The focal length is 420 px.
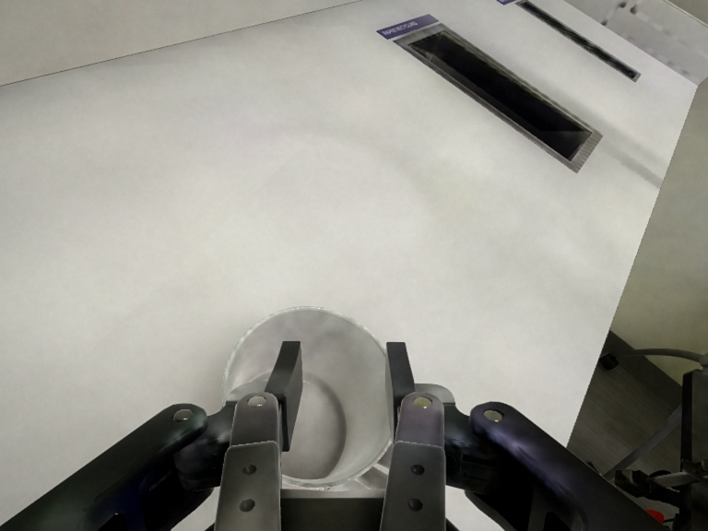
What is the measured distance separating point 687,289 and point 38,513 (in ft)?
5.464

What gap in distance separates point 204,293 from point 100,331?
72 millimetres

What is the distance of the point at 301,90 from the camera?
1.688ft

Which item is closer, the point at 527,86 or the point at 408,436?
the point at 408,436

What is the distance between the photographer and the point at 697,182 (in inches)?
45.28

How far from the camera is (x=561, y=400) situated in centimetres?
36.8

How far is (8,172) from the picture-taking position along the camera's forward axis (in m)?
0.333

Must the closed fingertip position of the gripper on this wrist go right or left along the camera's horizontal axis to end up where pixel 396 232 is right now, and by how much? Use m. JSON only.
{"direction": "right", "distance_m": 0.048}

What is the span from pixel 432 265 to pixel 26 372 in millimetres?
328

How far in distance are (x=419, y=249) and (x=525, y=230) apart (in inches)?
6.03

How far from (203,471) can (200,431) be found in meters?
0.014

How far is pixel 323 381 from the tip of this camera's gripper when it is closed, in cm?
14.2

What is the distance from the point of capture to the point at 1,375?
10.02 inches

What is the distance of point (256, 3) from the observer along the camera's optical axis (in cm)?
54.4

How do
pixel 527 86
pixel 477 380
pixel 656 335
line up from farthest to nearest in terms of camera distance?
1. pixel 656 335
2. pixel 527 86
3. pixel 477 380

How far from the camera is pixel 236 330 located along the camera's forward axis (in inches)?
12.40

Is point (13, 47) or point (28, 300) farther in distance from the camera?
point (13, 47)

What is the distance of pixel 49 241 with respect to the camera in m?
0.311

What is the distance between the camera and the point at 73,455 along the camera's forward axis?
243mm

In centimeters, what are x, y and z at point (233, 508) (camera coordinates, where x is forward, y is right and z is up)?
(7.9, -2.3, -4.6)

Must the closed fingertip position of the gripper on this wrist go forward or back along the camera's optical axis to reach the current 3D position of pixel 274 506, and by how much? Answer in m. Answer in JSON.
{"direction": "back", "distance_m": 0.086}

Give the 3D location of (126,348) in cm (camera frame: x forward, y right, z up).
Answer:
(28.5, -15.5, -5.6)

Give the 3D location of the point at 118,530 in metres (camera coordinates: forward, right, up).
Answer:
(0.097, -0.055, -0.061)

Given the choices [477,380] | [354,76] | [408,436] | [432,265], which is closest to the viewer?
[408,436]

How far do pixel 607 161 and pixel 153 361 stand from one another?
68.7cm

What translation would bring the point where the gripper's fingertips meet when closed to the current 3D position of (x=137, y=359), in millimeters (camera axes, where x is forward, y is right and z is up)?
(117, -142, -25)

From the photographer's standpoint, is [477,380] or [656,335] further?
[656,335]
